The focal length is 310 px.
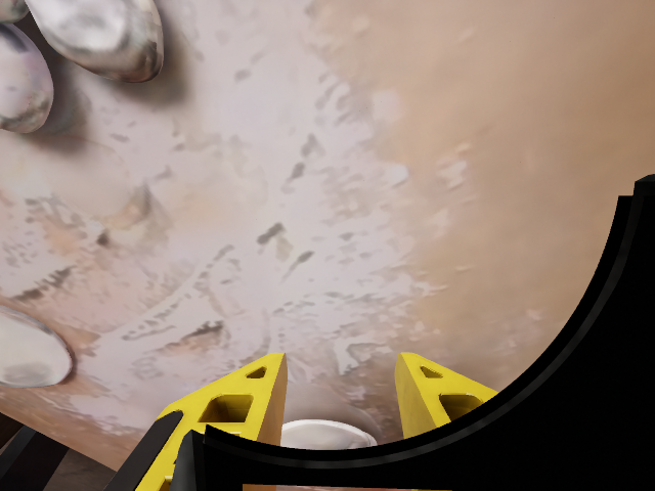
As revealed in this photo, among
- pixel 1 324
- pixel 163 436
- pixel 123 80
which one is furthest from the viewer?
pixel 1 324

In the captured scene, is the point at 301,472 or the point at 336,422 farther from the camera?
the point at 336,422

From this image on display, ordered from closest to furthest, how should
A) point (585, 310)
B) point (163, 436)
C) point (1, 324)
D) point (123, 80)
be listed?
point (585, 310)
point (163, 436)
point (123, 80)
point (1, 324)

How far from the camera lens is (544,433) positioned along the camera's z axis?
14mm

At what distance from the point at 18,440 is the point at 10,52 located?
451mm

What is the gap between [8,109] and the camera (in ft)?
0.295

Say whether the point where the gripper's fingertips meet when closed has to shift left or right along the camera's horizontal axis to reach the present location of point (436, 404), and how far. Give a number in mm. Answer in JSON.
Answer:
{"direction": "right", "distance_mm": 22}

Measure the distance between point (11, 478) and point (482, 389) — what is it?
46.3 centimetres

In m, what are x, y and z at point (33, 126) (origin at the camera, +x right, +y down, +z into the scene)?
(-0.091, -0.037, 0.097)

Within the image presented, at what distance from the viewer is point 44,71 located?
0.297ft

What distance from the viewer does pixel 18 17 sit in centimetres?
8.3

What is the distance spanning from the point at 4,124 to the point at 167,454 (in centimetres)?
10.5

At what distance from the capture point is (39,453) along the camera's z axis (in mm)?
336

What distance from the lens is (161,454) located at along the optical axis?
0.065m

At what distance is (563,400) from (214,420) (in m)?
0.089

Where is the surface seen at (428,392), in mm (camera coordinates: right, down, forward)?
(27, 39, 83)

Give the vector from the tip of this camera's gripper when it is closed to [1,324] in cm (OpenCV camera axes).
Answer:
(-16.4, -0.1, 4.6)

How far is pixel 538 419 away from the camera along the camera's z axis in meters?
0.014

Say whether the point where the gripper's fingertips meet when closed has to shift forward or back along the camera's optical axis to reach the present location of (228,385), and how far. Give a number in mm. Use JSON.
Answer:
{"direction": "back", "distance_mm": 21}

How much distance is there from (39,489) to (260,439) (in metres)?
0.434

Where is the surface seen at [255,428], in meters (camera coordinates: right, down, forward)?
(-0.016, 0.042, 0.071)

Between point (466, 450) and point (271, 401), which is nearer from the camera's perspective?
point (466, 450)

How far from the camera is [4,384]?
0.593 feet

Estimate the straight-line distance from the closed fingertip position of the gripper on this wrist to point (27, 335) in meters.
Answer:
0.165

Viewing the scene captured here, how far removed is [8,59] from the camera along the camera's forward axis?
8.4cm
